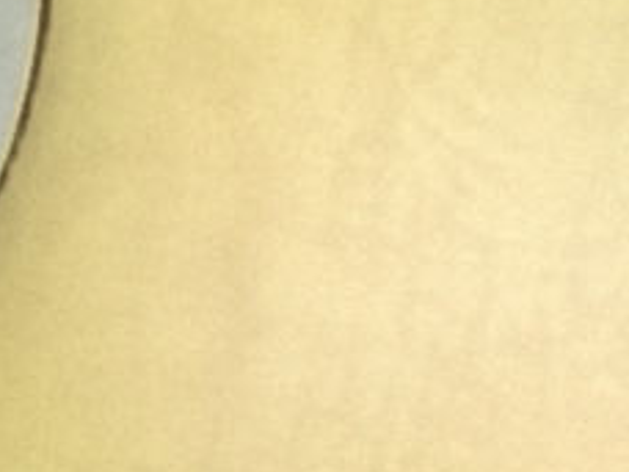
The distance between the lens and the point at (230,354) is 53.9 centimetres.
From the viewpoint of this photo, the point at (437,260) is 53.3 centimetres away.
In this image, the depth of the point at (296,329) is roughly 53.7 centimetres.
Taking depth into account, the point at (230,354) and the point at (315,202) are 4.0 centimetres apart.
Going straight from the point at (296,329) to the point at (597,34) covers 9.6 centimetres.
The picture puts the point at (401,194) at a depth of 53.8 centimetres.
